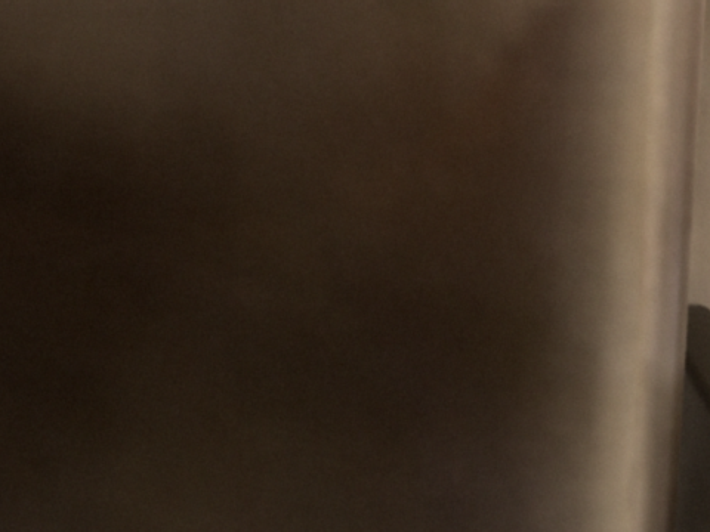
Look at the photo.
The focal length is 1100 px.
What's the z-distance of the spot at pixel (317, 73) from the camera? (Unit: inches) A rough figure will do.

2 in, roughly.

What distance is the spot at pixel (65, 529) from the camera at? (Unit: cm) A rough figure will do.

Approximately 7 cm.

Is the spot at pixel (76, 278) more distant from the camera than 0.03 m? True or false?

True.

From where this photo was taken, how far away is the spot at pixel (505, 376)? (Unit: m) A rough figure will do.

That's 0.06 m.

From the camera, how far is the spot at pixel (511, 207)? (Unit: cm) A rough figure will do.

Roughly 6 cm from the viewpoint.

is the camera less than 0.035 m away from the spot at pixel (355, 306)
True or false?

False.

